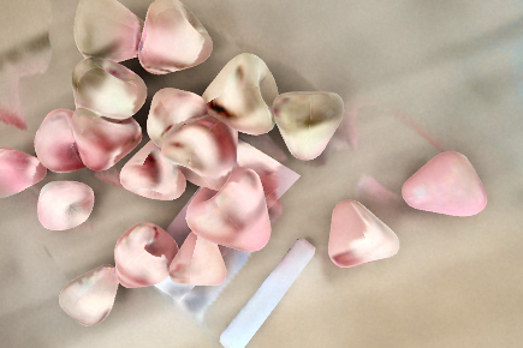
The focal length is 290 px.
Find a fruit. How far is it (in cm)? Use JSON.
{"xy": [201, 267], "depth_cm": 14.6}
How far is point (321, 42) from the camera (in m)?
0.176
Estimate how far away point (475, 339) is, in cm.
14.8
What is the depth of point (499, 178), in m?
0.153
